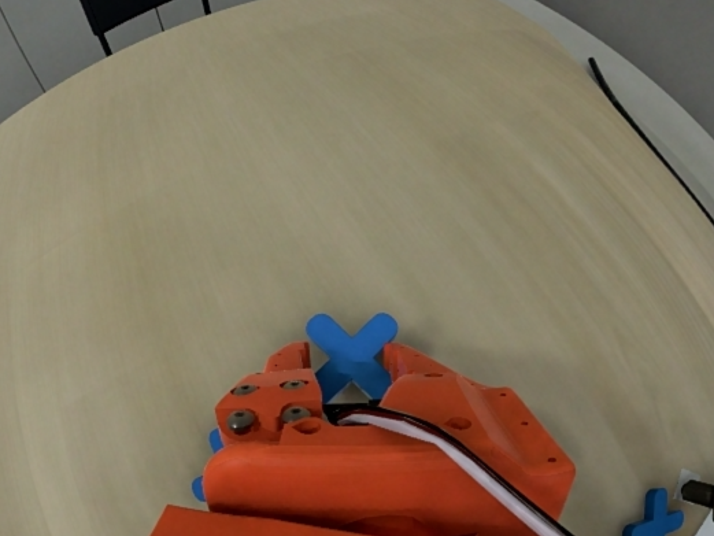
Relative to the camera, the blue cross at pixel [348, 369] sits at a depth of 0.14 meters.
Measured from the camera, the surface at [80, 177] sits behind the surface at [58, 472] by 0.10 meters.
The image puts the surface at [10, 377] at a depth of 0.15 meters.
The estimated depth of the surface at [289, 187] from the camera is 0.22 meters.
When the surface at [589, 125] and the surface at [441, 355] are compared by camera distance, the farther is the surface at [589, 125].
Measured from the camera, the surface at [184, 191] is 0.22 meters away.
